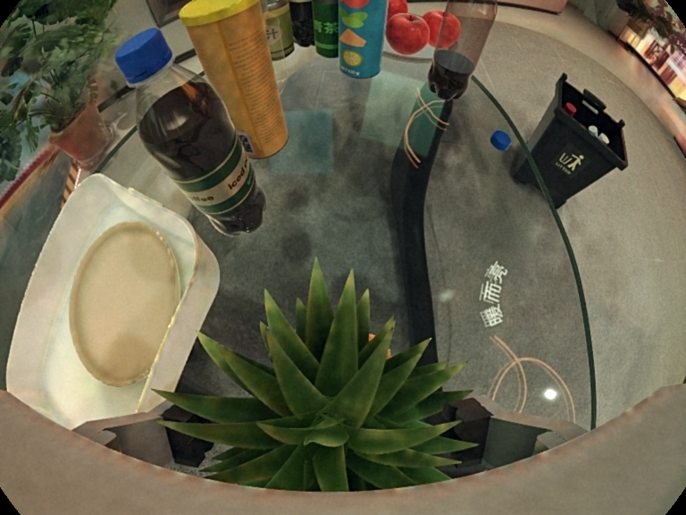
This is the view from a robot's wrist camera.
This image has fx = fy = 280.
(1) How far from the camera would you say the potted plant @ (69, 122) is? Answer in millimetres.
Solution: about 677 millimetres
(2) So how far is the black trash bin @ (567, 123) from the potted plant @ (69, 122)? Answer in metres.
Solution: about 1.689 metres
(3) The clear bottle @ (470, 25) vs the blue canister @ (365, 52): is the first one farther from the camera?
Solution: nope
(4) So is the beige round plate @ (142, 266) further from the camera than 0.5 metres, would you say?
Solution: nope
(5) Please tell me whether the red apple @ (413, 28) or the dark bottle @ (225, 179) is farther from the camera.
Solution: the red apple
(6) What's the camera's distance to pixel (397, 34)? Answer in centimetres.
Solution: about 34.7 centimetres
